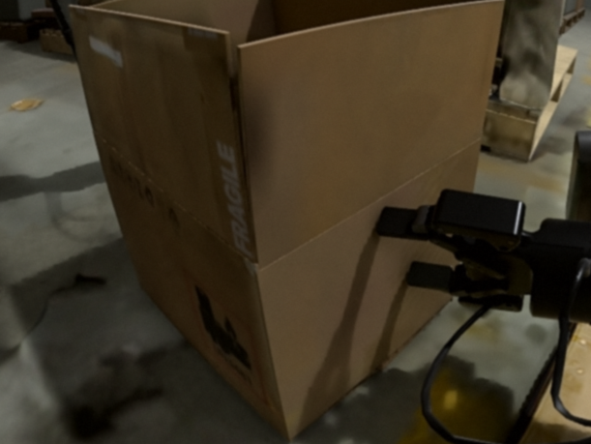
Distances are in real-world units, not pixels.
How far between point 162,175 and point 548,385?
0.417 metres

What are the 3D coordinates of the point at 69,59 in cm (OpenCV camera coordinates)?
(-101.0, -68.4, 178.3)

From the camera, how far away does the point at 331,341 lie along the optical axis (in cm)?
36.5

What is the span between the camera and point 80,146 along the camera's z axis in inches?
38.49

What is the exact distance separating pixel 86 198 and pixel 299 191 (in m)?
0.644

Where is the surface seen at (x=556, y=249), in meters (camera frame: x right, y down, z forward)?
(0.171, 0.020, 0.271)

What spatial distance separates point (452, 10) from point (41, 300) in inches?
23.13

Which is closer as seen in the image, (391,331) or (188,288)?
(188,288)

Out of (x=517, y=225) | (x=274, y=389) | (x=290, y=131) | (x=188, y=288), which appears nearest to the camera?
(x=290, y=131)

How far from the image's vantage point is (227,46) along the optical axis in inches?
7.71

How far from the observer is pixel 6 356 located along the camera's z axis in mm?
474

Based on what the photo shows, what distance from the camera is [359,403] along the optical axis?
0.436 meters

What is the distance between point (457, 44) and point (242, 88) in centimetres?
18.3

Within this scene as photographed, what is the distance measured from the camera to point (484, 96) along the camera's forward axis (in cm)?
36.6

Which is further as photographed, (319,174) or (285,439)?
(285,439)

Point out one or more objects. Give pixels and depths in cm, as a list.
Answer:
- brown cardboard box [254, 198]: 24.2 cm

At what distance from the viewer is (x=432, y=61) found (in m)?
0.291

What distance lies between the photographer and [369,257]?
0.349 meters
